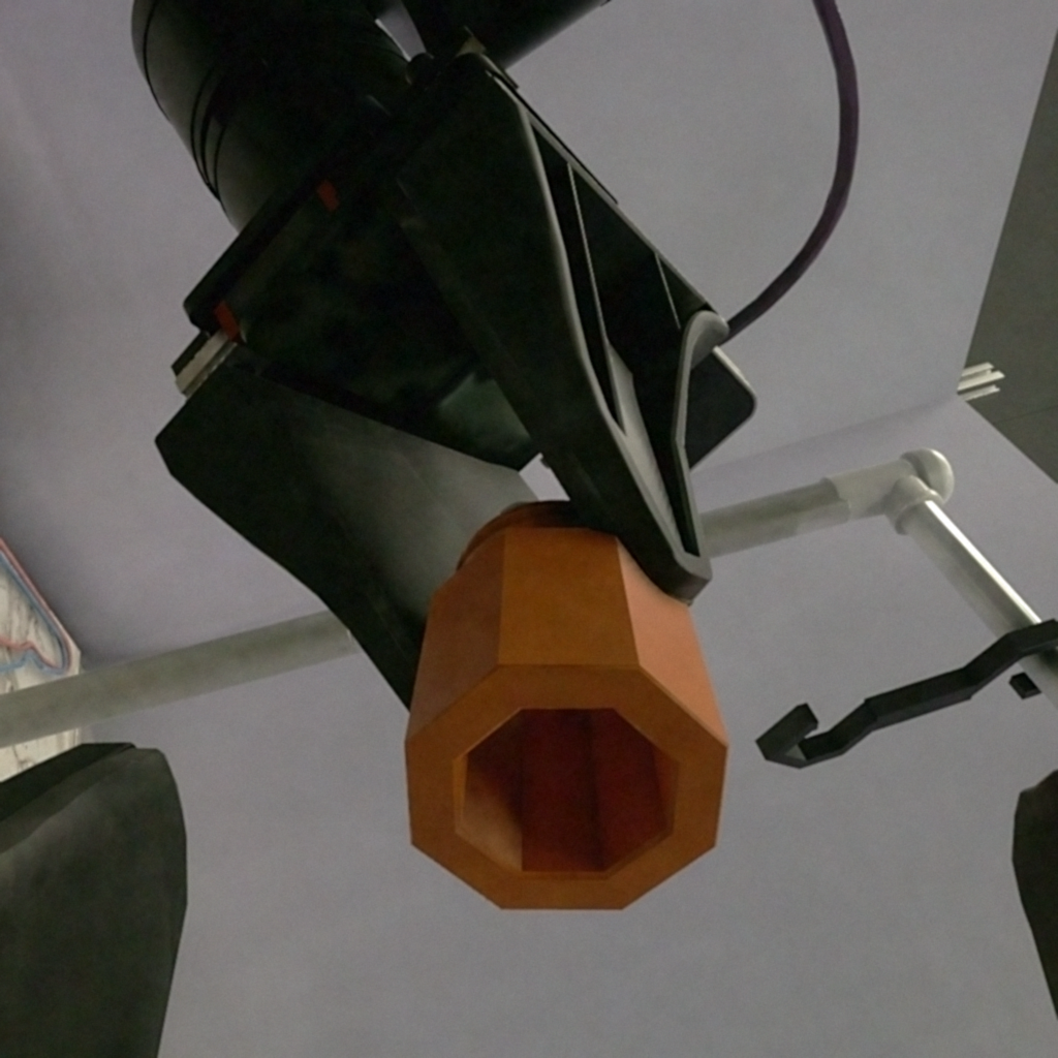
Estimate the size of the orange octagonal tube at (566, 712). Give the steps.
True size: about 5.2 cm
Edge pixels: (566, 500), (566, 910)
Size in pixels = 910 - 500 = 410 px
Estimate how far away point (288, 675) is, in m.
0.815
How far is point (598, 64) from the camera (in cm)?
65.6
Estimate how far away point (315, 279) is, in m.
0.152
